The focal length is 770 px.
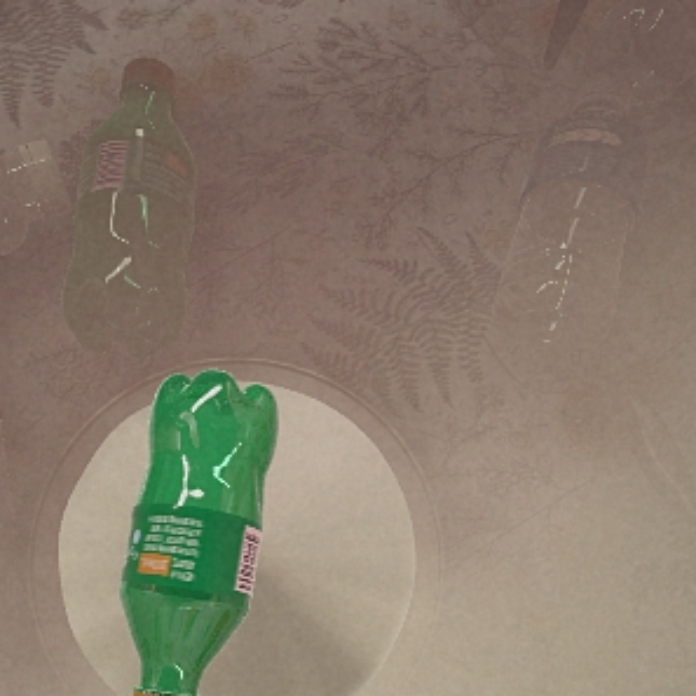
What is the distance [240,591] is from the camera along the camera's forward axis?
12.64 inches

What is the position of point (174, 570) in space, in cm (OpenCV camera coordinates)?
(-7.4, 9.7, 30.9)

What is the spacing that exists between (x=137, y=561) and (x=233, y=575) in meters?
0.042

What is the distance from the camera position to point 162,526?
318mm

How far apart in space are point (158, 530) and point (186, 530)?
0.043 ft

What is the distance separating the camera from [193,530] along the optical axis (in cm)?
31.6

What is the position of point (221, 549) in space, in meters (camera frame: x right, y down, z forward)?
(-0.056, 0.090, 0.318)

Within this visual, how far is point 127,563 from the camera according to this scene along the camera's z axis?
0.323 metres

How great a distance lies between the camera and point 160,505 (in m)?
0.322

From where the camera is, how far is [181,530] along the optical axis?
12.44 inches

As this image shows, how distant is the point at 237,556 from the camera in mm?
323

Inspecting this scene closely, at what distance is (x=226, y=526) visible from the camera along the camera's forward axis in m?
0.322
